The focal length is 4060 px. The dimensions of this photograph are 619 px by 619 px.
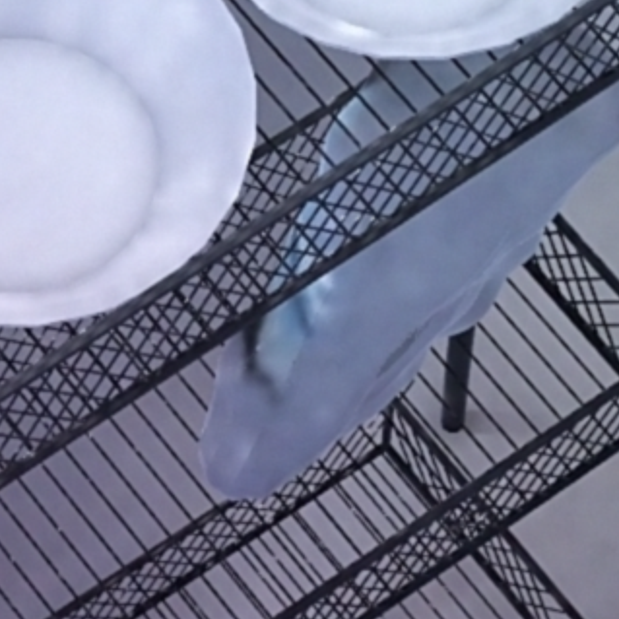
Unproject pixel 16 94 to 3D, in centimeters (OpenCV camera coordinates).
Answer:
(-9.9, -7.3, 138.0)

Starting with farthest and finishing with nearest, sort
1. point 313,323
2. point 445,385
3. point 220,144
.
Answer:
point 445,385 > point 313,323 > point 220,144

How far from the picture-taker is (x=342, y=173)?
130.5cm

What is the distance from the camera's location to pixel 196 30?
4.449 ft

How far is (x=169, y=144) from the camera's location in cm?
136.6

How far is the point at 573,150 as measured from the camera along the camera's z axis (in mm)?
1522

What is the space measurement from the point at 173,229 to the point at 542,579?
2.295 ft

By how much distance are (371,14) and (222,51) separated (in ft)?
0.23

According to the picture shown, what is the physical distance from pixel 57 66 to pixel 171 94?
0.145 ft

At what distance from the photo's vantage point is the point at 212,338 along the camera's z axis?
4.421 feet

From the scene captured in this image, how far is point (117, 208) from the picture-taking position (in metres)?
1.36

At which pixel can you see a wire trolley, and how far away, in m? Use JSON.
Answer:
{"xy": [455, 394], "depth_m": 2.218}

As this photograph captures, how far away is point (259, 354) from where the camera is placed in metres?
1.61

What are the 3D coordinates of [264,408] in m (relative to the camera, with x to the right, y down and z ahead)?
(-0.018, 0.039, 1.625)

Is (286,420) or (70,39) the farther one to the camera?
(286,420)

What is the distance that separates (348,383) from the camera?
5.312 ft

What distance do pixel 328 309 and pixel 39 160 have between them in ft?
0.79

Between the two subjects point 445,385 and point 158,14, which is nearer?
point 158,14
